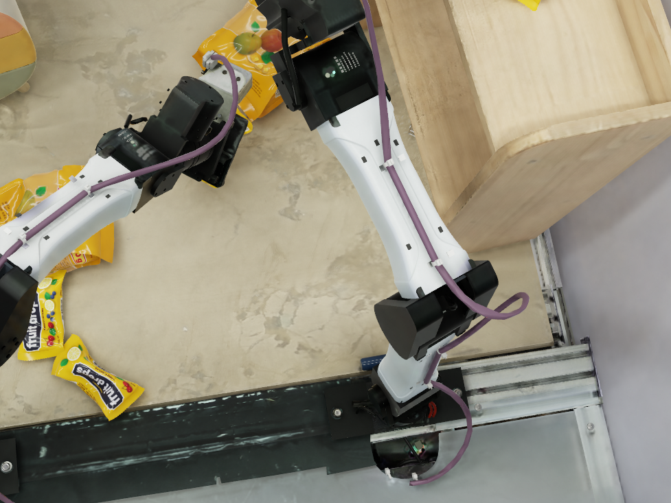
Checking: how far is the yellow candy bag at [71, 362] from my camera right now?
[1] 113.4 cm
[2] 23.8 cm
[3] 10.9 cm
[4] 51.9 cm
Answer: 1
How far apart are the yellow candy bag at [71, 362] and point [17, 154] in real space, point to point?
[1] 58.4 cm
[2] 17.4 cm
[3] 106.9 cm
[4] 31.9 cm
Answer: 4
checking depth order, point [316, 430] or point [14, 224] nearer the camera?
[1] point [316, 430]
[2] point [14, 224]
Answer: 2
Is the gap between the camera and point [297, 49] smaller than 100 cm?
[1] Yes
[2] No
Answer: 1
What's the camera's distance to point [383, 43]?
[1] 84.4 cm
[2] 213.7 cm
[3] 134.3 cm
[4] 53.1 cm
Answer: 3
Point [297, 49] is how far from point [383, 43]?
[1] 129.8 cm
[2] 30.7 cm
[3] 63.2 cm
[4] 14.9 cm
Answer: 3
